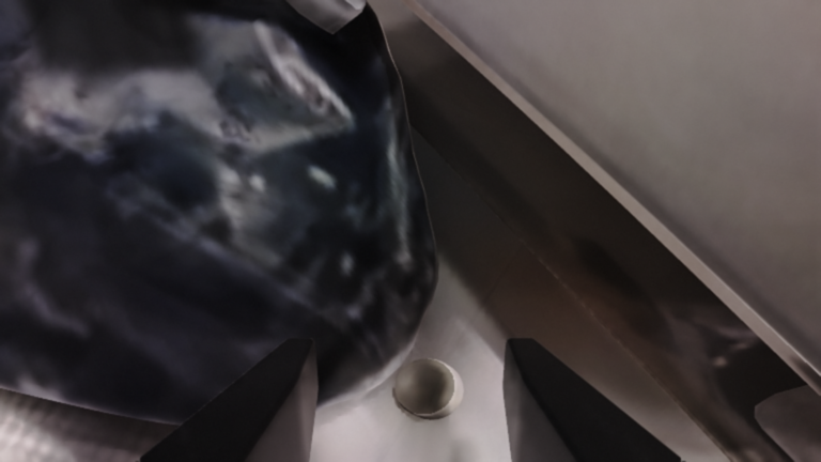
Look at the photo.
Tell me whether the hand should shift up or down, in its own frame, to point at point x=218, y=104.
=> up
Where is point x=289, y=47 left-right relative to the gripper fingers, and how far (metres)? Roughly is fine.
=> left 0.03
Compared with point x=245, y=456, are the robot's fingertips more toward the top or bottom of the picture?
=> Top
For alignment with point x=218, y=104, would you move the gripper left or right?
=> left
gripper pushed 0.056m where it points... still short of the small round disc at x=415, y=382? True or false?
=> False
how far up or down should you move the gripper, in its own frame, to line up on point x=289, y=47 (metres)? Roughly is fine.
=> up 0.04
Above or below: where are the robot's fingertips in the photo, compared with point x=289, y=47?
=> Below
